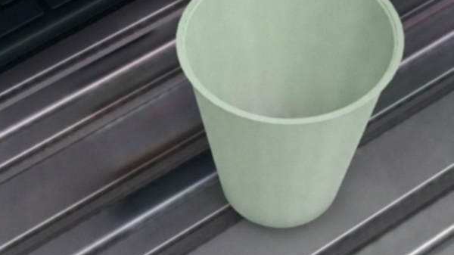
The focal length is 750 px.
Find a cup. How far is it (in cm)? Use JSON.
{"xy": [306, 66], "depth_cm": 31.5}
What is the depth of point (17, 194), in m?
0.345
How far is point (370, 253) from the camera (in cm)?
31.1
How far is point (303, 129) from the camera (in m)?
0.246
